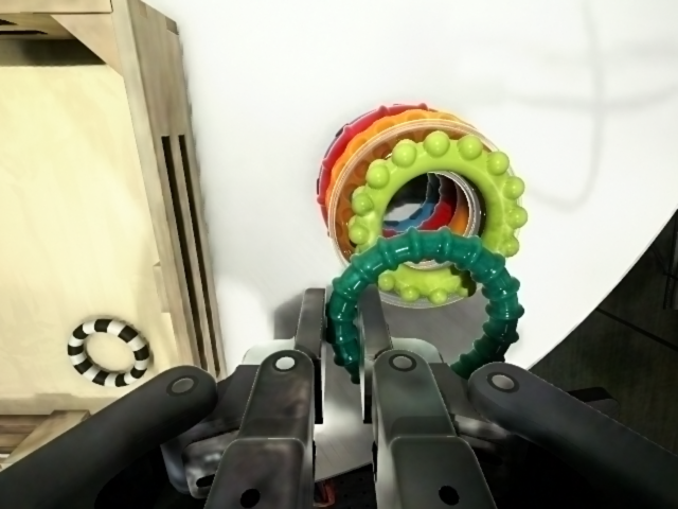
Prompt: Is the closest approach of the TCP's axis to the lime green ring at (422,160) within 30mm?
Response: Nope

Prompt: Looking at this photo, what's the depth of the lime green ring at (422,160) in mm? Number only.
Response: 126

